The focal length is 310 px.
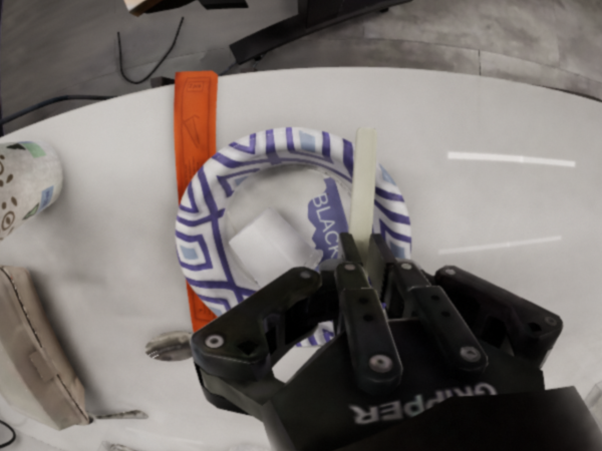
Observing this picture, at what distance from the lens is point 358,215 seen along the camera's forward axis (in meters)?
0.160

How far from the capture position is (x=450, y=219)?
22.3 cm

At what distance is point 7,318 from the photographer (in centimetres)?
19.2

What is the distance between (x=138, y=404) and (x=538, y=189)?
491 mm

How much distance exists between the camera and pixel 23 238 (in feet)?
0.742

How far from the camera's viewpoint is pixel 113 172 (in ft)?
0.680

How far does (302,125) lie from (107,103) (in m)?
0.148

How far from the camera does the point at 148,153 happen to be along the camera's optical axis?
8.00 inches

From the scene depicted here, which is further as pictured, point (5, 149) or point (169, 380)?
point (169, 380)

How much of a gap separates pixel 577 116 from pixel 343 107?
221 millimetres

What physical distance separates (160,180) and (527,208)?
30.1cm

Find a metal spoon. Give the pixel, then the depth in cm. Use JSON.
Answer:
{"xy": [181, 349], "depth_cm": 26.3}

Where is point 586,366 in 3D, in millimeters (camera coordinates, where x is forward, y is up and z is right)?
(312, -227, 462)

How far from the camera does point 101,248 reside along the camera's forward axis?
0.753 ft

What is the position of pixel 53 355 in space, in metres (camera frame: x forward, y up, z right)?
(0.248, -0.144, -0.278)

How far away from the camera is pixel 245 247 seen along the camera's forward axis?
18.2 centimetres

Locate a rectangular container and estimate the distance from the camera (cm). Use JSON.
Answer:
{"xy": [13, 314], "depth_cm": 19.8}

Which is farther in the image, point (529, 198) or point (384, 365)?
point (529, 198)

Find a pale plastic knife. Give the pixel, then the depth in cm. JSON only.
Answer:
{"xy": [367, 143], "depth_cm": 14.6}

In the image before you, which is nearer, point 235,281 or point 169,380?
point 235,281
